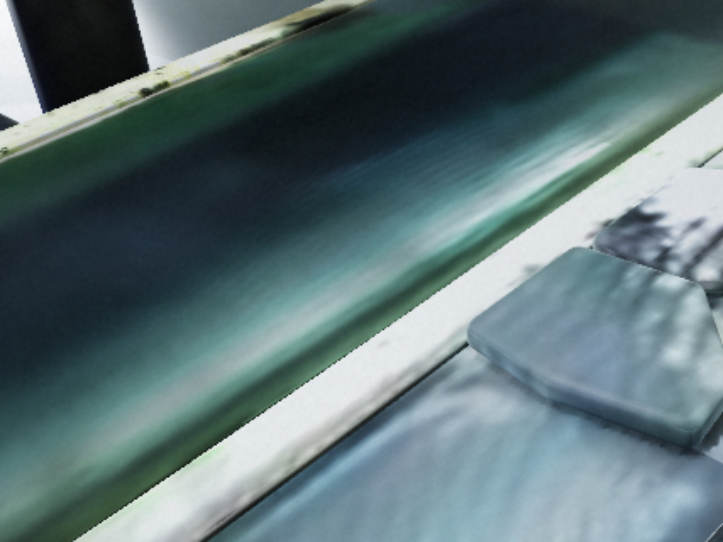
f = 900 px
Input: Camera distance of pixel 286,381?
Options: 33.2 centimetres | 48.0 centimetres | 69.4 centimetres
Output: 48.0 centimetres
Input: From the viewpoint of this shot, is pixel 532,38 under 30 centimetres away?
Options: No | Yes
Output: No
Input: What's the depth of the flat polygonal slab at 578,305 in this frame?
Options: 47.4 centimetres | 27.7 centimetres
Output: 47.4 centimetres
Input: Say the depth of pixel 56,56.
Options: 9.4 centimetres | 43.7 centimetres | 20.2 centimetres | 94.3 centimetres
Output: 94.3 centimetres
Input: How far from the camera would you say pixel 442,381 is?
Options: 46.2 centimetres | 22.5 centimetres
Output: 46.2 centimetres
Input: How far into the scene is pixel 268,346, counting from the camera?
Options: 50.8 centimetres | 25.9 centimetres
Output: 50.8 centimetres
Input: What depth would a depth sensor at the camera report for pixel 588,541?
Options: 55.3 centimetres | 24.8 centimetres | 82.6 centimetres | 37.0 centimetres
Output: 37.0 centimetres
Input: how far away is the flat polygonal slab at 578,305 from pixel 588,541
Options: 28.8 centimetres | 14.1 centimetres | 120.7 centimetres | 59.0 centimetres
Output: 14.1 centimetres
